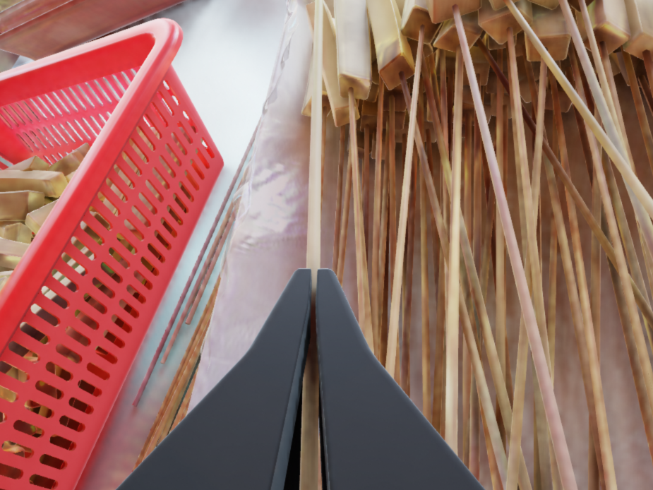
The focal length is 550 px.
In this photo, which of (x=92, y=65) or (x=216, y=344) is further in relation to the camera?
(x=92, y=65)

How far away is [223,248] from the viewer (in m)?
0.361

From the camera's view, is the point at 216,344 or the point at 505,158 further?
the point at 505,158

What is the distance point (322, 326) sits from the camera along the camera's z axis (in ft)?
0.287

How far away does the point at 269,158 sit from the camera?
295 millimetres

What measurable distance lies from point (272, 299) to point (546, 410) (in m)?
0.150

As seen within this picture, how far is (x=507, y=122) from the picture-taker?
282mm

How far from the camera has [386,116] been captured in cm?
30.9

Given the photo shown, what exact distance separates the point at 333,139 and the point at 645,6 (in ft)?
0.549

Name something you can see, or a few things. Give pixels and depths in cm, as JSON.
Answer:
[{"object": "loaded skewer", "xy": [421, 28], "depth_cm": 26.1}, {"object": "red plastic basket", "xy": [94, 60], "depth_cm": 38.5}]

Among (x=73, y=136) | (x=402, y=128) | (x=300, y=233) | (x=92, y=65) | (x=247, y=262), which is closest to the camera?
(x=247, y=262)

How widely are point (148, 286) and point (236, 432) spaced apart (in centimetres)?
32.7

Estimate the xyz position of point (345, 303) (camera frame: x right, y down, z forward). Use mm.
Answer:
(3, 10, 96)

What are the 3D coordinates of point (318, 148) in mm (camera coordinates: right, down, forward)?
(-2, -25, 145)

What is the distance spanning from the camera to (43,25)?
67.9cm

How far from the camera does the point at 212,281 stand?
347mm

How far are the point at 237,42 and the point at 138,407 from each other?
1.167ft

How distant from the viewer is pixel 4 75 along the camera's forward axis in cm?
43.9
